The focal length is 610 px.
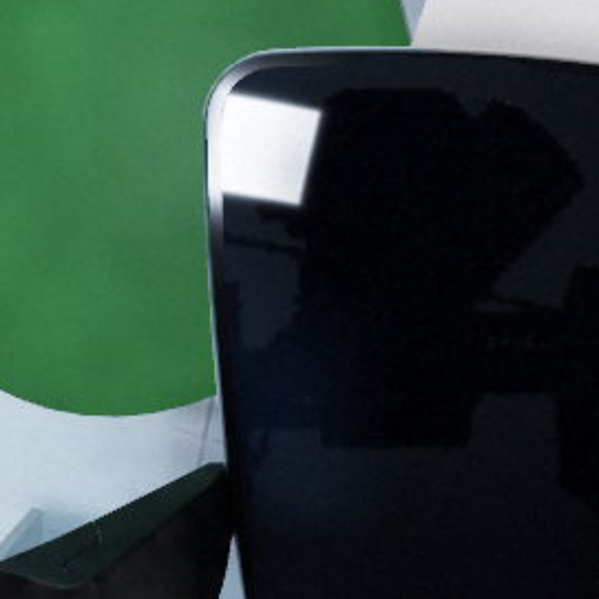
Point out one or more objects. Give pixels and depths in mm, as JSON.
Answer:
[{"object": "black phone", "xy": [392, 456], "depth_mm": 96}]

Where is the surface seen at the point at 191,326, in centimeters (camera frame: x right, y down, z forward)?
(-8.1, 1.9, 44.6)

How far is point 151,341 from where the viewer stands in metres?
0.45

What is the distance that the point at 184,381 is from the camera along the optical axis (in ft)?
1.50

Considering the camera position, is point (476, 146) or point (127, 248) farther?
point (127, 248)

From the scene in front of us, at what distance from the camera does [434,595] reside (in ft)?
0.33

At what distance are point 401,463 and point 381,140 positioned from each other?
2.04 inches

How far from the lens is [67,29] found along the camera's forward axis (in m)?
0.41

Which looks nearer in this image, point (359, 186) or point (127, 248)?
point (359, 186)

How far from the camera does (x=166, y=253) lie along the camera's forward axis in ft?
1.43

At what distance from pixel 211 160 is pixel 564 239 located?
55mm

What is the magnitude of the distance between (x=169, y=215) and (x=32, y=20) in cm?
19.7

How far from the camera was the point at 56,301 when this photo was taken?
0.45 m

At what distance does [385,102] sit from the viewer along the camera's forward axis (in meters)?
0.09

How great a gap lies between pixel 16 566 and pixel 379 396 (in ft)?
0.20

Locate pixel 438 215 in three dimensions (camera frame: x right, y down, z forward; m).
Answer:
(0.021, -0.013, 0.089)

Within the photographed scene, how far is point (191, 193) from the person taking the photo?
16.73 inches
